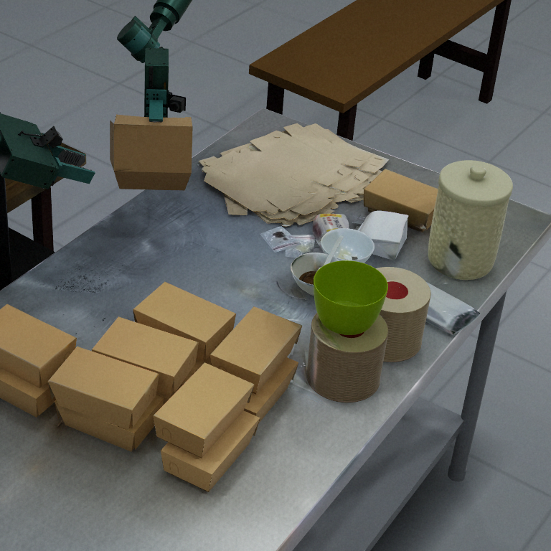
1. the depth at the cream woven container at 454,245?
2.38 metres
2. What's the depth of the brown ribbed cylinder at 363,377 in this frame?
2.12 metres
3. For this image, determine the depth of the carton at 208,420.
1.93 metres
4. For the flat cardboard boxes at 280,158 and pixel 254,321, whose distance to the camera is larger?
the flat cardboard boxes at 280,158
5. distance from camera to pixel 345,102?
3.50 metres
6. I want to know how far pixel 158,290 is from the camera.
2.17 metres
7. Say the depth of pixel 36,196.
3.17 metres
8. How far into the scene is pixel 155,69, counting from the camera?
2.38 metres
